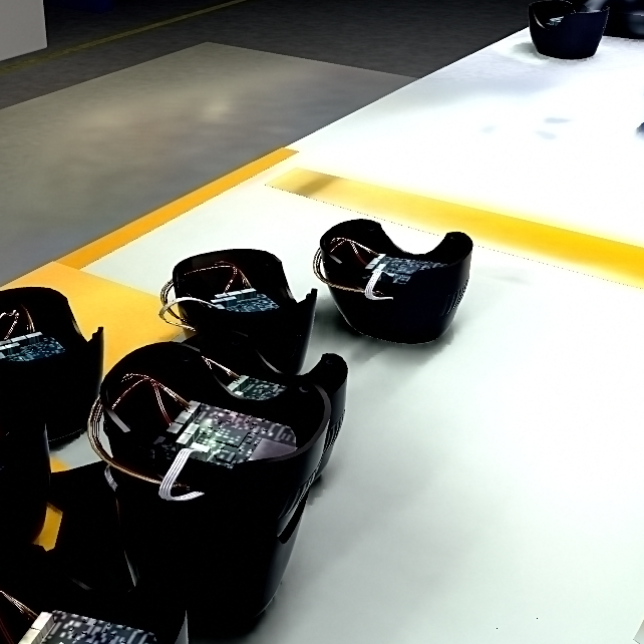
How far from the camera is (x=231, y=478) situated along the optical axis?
35.0cm

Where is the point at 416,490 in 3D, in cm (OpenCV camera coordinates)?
(4.4, 8.0, 47.4)

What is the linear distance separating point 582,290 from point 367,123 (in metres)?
0.362

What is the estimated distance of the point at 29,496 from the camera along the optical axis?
0.393m

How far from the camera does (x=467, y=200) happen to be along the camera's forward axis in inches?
31.76

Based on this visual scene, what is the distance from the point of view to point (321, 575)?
0.417 m

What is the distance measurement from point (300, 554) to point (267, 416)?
6.5cm

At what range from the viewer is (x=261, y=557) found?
1.205 feet

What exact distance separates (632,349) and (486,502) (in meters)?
0.184

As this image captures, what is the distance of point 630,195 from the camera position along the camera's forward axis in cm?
82.9

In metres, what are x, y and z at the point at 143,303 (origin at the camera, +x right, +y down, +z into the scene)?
(-0.114, -0.012, 0.627)

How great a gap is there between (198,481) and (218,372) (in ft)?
0.407

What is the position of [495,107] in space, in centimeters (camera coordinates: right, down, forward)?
(16.7, -20.8, 102.8)

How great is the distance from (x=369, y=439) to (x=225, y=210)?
0.314 m

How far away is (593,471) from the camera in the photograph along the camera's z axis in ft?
1.630

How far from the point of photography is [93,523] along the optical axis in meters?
0.432

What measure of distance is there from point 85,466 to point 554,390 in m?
0.259

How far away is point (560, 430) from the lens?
1.728ft
